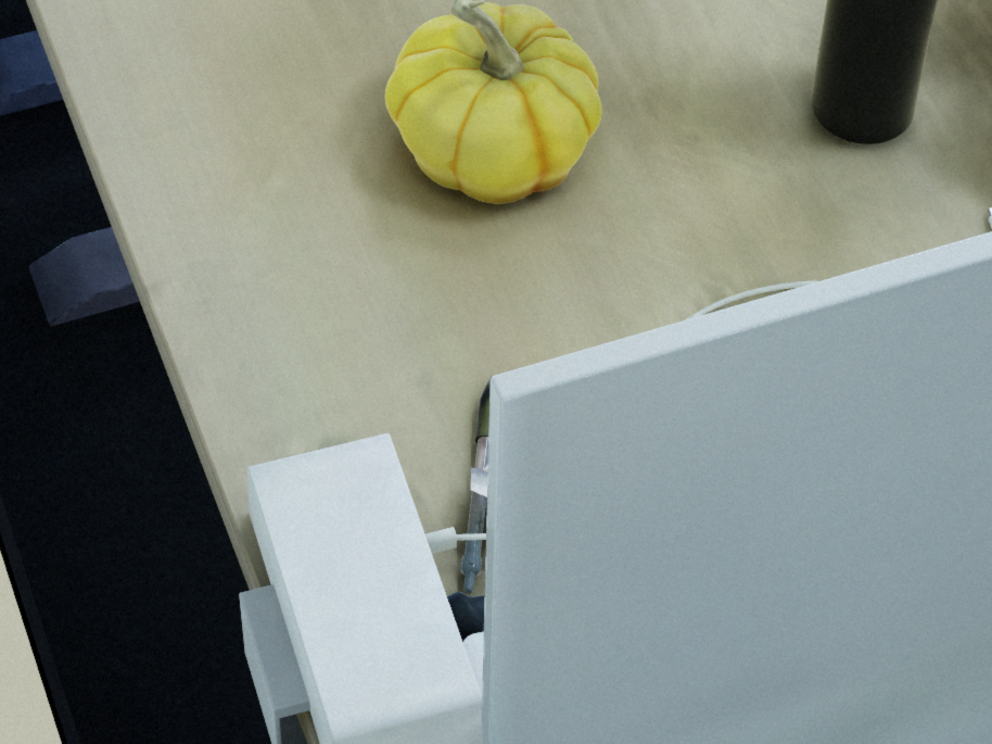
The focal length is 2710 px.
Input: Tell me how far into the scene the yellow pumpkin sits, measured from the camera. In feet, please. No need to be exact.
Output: Approx. 5 feet.
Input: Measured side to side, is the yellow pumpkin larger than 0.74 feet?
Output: No.
